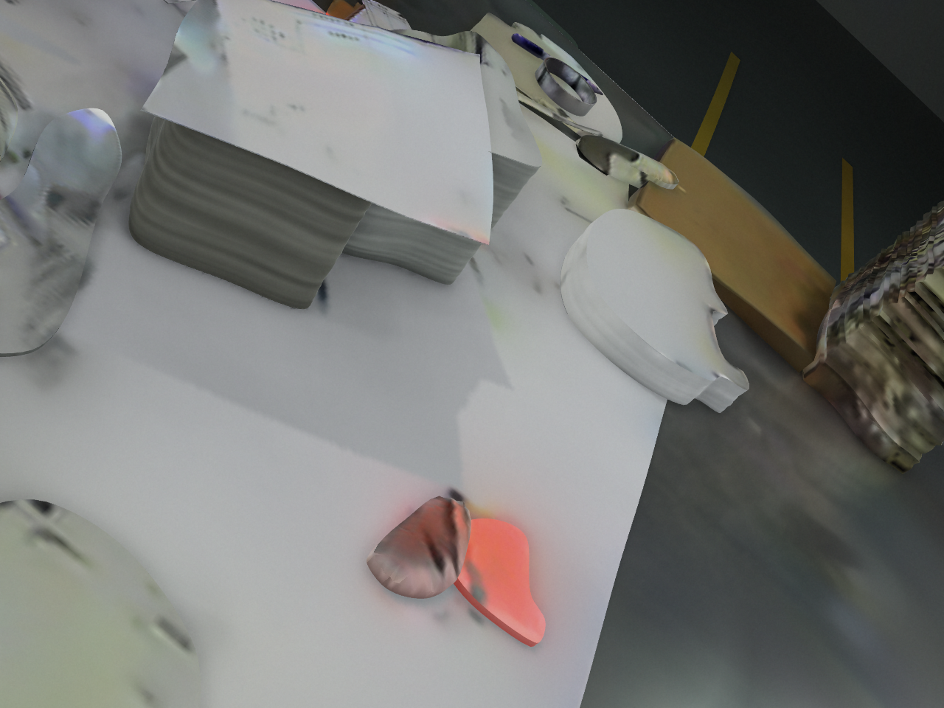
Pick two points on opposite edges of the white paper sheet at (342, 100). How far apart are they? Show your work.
Actual size ≈ 22.6 cm
Opposite edges: (173, 42), (490, 152)
Size in the image = √((490 − 173)² + (152 − 42)²) = 336 px
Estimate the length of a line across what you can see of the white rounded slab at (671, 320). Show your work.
Actual size ≈ 21.6 cm
Opposite edges: (580, 236), (747, 390)
Size in the image = √((747 − 580)² + (390 − 236)²) = 227 px
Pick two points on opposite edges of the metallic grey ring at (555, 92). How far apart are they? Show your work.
Actual size ≈ 8.0 cm
Opposite edges: (540, 65), (591, 108)
Size in the image = √((591 − 540)² + (108 − 65)²) = 67 px
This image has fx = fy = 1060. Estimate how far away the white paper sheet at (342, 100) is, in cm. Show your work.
Depth = focal length × actual size ÷ size in the image = 1060 × 22.6 ÷ 336 = 71.3 cm
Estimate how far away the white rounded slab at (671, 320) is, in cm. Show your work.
Depth = focal length × actual size ÷ size in the image = 1060 × 21.6 ÷ 227 = 100.9 cm
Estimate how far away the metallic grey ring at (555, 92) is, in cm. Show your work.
Depth = focal length × actual size ÷ size in the image = 1060 × 8.0 ÷ 67 = 126.6 cm
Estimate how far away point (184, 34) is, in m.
0.638
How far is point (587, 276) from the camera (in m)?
0.951
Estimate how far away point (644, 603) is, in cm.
75.6
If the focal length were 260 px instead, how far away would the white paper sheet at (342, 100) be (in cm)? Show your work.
Depth = focal length × actual size ÷ size in the image = 260 × 22.6 ÷ 336 = 17.5 cm
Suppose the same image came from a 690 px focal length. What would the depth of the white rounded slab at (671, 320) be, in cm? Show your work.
Depth = focal length × actual size ÷ size in the image = 690 × 21.6 ÷ 227 = 65.7 cm
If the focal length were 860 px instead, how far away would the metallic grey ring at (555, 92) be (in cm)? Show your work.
Depth = focal length × actual size ÷ size in the image = 860 × 8.0 ÷ 67 = 102.7 cm
